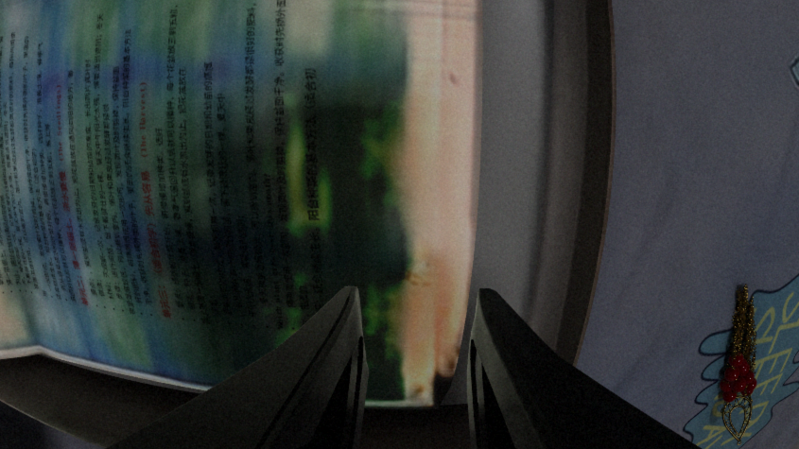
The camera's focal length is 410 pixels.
Q1. Where does the red bead hair clip sit laterally compared with the fingertips (mm)?
A1. Lining my fingers up with the red bead hair clip takes a sideways move of 187 mm to the right.

Q2. Which side of the fingers is pixel 330,23 on, and how far over (mm)?
A2. The lateral shift required before the jaws line up with pixel 330,23 is 27 mm to the left.

Q3. Does the extended centerline of the gripper come within 40 mm of pixel 543,62? Yes or no?
A3. No.

Q4. What is the depth gap between the gripper fingertips and the red bead hair clip, along the approach direction only (mm)?
A4. The gripper's remaining advance to be level with the red bead hair clip is 27 mm.

Q5. lateral delta fingertips to pixel 410,43
Report lengths in mm.
A5. Relative to the jaws, the side-to-side position of pixel 410,43 is 2 mm to the left.

Q6. Self-check: in my camera frame, up or down to aim at the red bead hair clip?
A6. Aiming the end effector at the red bead hair clip requires, in the camera image, a move down.

